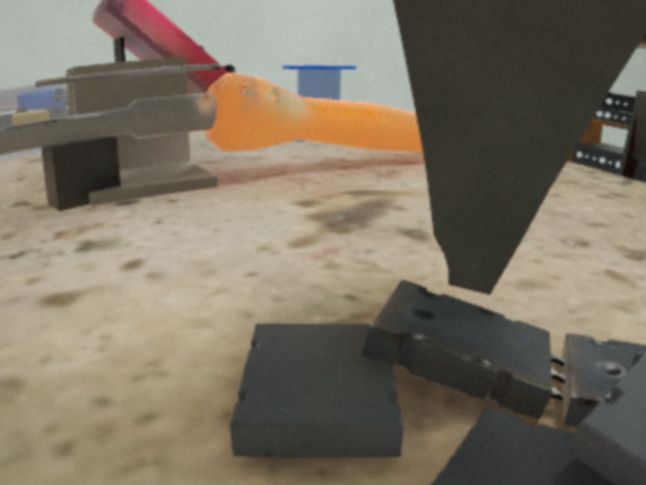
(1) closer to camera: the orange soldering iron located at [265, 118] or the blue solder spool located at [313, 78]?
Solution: the orange soldering iron
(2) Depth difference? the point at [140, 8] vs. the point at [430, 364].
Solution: 391 millimetres
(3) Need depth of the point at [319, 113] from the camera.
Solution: 221 millimetres
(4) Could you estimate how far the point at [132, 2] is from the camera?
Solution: 455 millimetres
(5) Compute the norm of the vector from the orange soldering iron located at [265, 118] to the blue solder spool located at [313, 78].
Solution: 112 millimetres
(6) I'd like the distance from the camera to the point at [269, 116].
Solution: 205 millimetres
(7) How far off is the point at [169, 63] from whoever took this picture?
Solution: 216 millimetres
